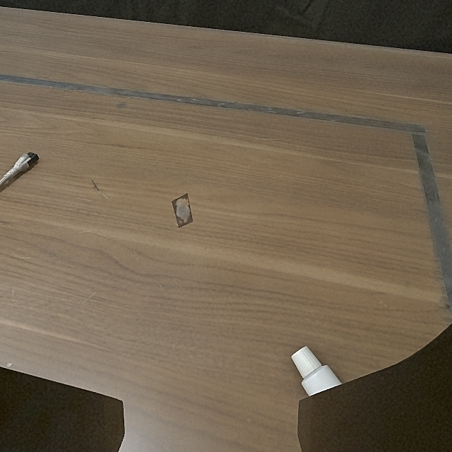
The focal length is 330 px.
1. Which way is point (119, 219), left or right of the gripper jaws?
Left.
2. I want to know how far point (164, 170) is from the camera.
15.8 inches.
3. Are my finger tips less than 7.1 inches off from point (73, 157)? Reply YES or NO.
NO.
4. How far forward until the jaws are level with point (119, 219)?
10.3 inches.
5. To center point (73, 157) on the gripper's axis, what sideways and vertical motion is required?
Left by 7.4 inches and up by 3.3 inches.
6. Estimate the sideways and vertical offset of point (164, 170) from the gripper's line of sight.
Left by 2.8 inches and up by 2.7 inches.
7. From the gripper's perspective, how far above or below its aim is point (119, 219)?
Up by 0.7 inches.
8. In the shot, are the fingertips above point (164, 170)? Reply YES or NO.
NO.
